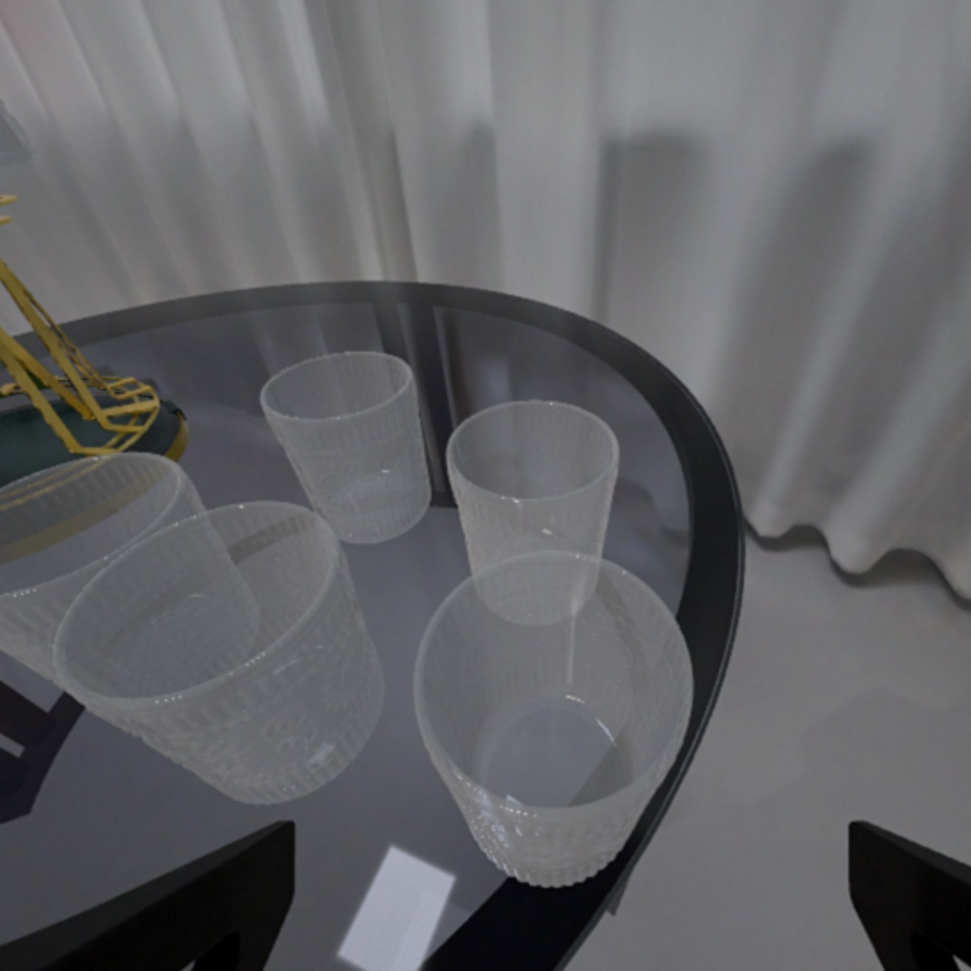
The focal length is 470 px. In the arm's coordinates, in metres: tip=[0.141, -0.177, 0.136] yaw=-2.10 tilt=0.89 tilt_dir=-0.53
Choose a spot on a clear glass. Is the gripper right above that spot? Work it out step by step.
Clear glass: at (592, 673)
Spot straight below the gripper: (560, 946)
Gap right in the picture ≈ 0.013 m
Gap up in the picture ≈ 0.078 m
Picture right, in the arm's axes = (cos(yaw), sin(yaw)) = (cos(-2.10), sin(-2.10)) = (-0.505, -0.863)
Picture up, in the arm's axes = (-sin(yaw), cos(yaw)) = (0.863, -0.505)
Move = gap right × picture right + gap up × picture up = 0.013 × (-0.505, -0.863) + 0.078 × (0.863, -0.505) = (0.061, -0.051) m
New position = tip + move = (0.141, -0.177) + (0.061, -0.051) = (0.202, -0.228) m
Distance to move = √(0.061² + (-0.051)²) = 0.080 m
Lined up (within 0.02 m)? 0.080 ≥ 0.02, so no
